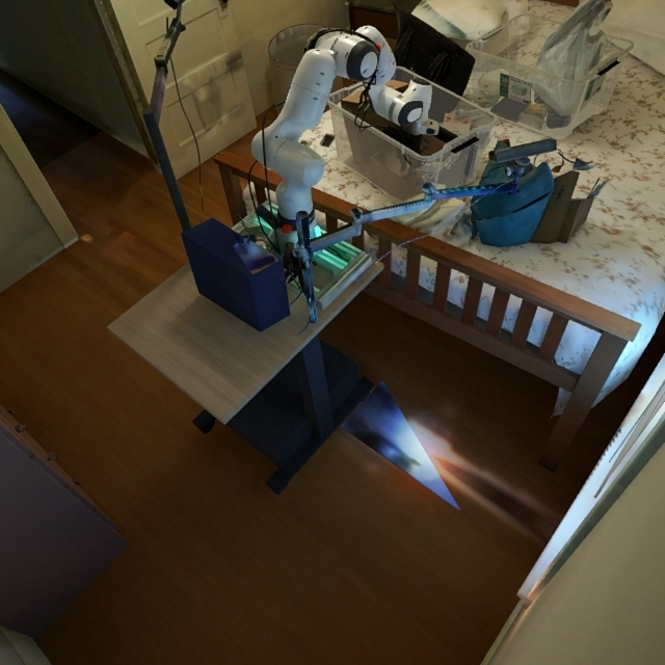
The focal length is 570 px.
pixel 234,134 vs the teal bag seen at 526,217 farther ... Pixel 234,134.
the teal bag seen at 526,217 distance from pixel 353,74 ... 0.71 m.
distance from pixel 299,418 to pixel 234,134 ... 2.31 m.
range delta pixel 213,21 minus pixel 299,418 ... 1.02 m.
depth to pixel 353,74 ... 1.59 m.
pixel 636,58 observed depth ... 2.70 m.
pixel 239,261 camera depth ... 1.66 m.
direct distance pixel 239,261–pixel 213,21 ... 2.27 m.
